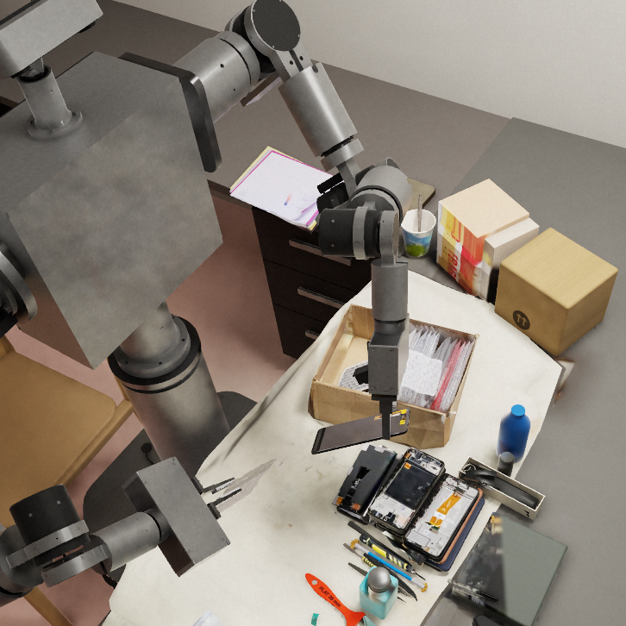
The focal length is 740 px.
The z-distance from the camera to the dark flat case @ [497, 563] is 46.5 inches.
The z-distance from the camera to the dark grey phone screen @ [362, 435] is 45.0 inches.
The z-distance from the camera to the brown carton @ [543, 295] is 56.1 inches.
The z-distance from the camera to the spot at pixel [11, 41] is 33.5 inches.
The z-distance from the camera to the spot at pixel [327, 516] is 51.4 inches.
The z-distance from the camera to the spot at pixel [372, 294] is 42.1 inches.
